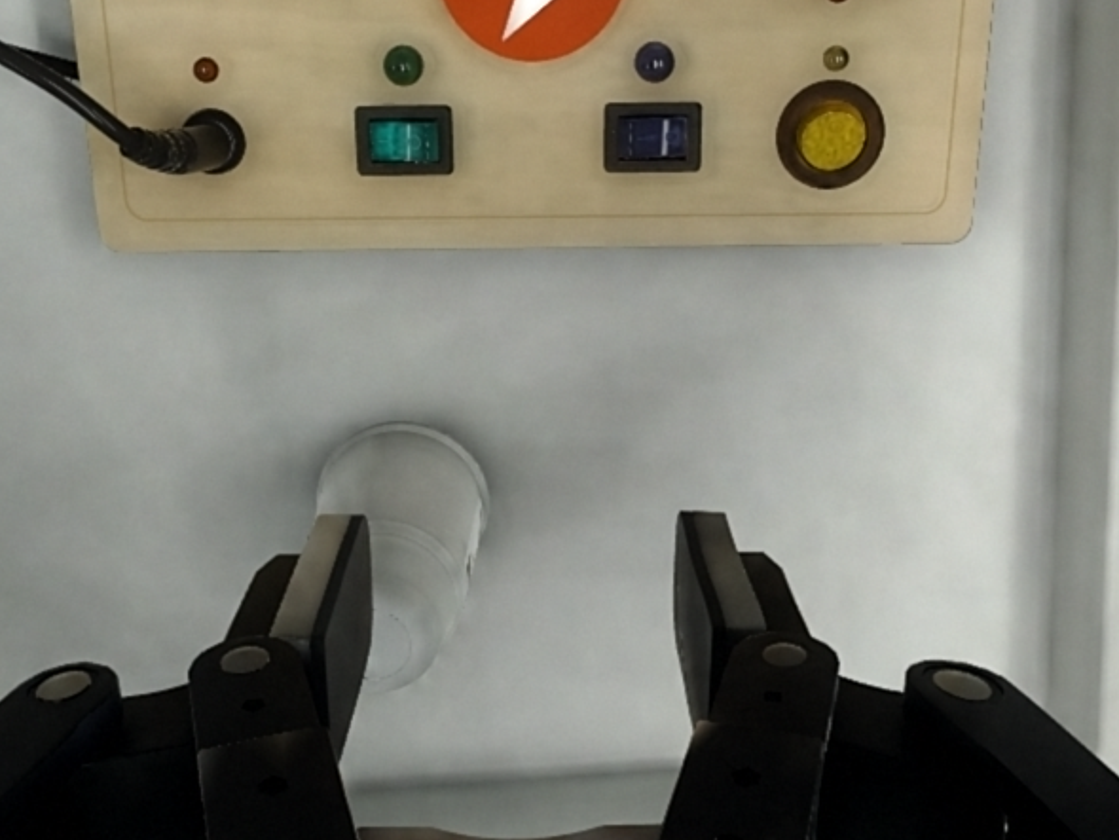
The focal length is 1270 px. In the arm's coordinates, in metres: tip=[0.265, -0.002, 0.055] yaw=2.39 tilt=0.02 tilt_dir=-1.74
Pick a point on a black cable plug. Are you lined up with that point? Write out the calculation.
Black cable plug: at (190, 154)
Where the gripper would land: (535, 315)
Offset right in the picture ≈ -0.068 m
Offset up in the picture ≈ 0.048 m
Picture right, in the arm's axes = (cos(yaw), sin(yaw)) = (cos(2.39), sin(2.39)) = (-0.731, 0.683)
Picture up, in the arm's axes = (-sin(yaw), cos(yaw)) = (-0.683, -0.731)
Move = offset right · picture right + offset up · picture up = -0.068 · (-0.731, 0.683) + 0.048 · (-0.683, -0.731) = (0.017, -0.082) m
New position = tip + move = (0.265, -0.002) + (0.017, -0.082) = (0.282, -0.084) m
Distance to move = √(0.017² + (-0.082)²) = 0.084 m
Lined up (within 0.02 m)? 0.084 ≥ 0.02, so no
